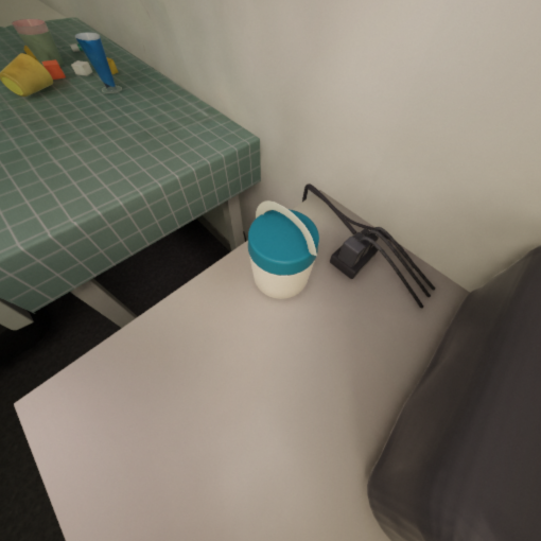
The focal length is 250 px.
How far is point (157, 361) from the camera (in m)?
0.35
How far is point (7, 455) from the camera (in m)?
0.83
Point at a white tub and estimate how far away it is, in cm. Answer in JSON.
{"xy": [294, 258], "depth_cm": 32.9}
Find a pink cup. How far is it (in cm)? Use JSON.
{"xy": [32, 29], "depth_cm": 69.1}
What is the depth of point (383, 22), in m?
0.32
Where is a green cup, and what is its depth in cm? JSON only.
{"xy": [45, 51], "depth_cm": 73.4}
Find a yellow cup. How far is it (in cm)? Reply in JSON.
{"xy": [18, 80], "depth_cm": 62.6}
